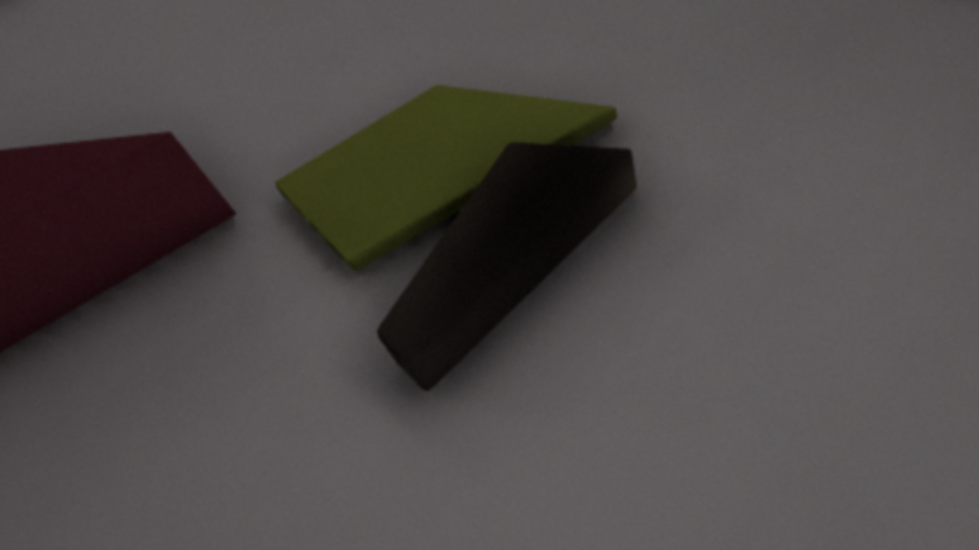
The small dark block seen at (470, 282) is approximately 15 millimetres in width.
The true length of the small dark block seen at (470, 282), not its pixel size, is 40 millimetres.
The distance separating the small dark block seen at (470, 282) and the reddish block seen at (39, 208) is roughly 62 millimetres.
